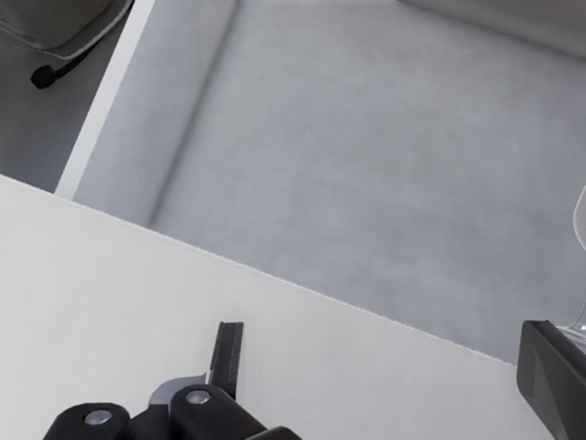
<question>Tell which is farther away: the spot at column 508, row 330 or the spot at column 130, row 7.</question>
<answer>the spot at column 130, row 7</answer>
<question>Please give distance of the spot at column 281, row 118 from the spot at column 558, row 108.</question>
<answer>20.0 cm</answer>
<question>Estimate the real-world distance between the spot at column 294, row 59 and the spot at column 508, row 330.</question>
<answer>24.7 cm</answer>
